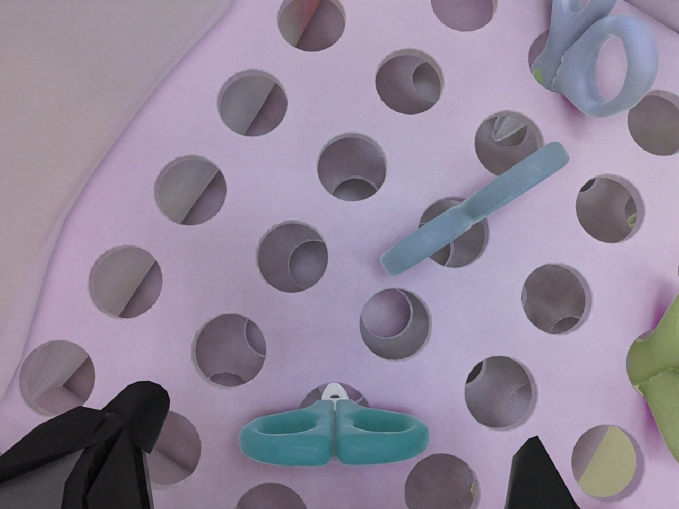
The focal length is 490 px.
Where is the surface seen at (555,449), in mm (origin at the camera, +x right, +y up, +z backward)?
(75, -68, -171)

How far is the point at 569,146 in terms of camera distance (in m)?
0.183

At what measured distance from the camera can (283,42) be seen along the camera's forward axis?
18.4 cm

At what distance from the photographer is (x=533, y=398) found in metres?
0.175

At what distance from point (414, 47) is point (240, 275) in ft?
0.350

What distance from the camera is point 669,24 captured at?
0.188 m

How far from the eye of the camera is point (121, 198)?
0.176 metres

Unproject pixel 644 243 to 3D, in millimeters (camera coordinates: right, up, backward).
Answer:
(111, 4, -180)

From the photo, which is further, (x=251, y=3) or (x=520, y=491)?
(x=251, y=3)

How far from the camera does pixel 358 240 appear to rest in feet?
0.581

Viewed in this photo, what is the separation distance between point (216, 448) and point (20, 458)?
0.101 metres

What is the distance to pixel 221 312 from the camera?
17.3 centimetres

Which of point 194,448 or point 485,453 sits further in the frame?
point 194,448

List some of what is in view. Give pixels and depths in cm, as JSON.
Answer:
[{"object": "teal scissors", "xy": [386, 431], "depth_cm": 16.0}, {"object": "light blue scissors", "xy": [566, 43], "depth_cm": 17.6}]

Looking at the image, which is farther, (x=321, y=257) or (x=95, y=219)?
(x=321, y=257)

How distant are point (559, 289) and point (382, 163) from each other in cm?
11.1

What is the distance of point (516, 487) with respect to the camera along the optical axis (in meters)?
0.100

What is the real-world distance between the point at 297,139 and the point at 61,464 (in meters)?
0.131
